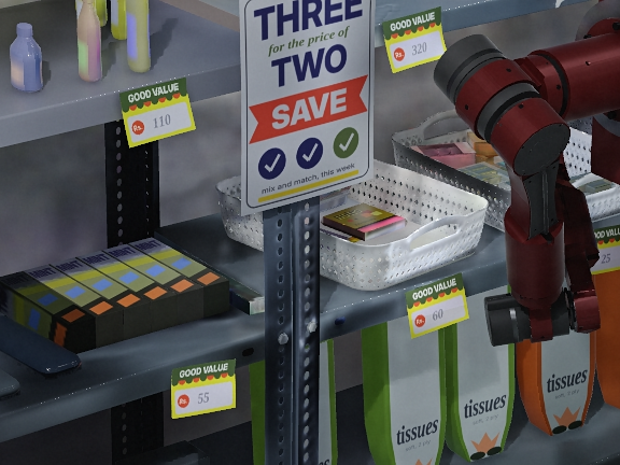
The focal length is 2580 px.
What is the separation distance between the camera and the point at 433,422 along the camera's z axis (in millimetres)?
3751

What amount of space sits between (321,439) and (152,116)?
684 millimetres

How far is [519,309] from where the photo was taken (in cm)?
331.1

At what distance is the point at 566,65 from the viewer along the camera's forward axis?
3069 millimetres

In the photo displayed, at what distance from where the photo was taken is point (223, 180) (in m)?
3.676

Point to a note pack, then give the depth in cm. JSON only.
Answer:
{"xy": [347, 220], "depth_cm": 368.7}

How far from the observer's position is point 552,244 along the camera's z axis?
315.5 centimetres

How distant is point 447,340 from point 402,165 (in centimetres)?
27.8

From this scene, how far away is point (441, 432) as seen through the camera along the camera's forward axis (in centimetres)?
376.5

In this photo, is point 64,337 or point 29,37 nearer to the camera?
point 29,37

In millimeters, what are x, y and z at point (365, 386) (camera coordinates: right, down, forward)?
(80, 223, 3721)

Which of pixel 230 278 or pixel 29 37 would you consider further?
pixel 230 278

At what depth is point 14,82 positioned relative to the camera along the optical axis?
10.191ft

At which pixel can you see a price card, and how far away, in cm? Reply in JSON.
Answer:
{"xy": [193, 386], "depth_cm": 331.1}

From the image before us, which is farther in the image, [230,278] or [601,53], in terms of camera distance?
[230,278]

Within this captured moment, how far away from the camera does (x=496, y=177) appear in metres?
3.798

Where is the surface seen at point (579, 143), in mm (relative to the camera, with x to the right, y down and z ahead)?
(407, -134, 3887)

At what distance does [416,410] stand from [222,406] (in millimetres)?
470

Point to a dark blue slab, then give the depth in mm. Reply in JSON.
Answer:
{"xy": [58, 357], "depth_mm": 3248}

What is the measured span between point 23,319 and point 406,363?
606 mm
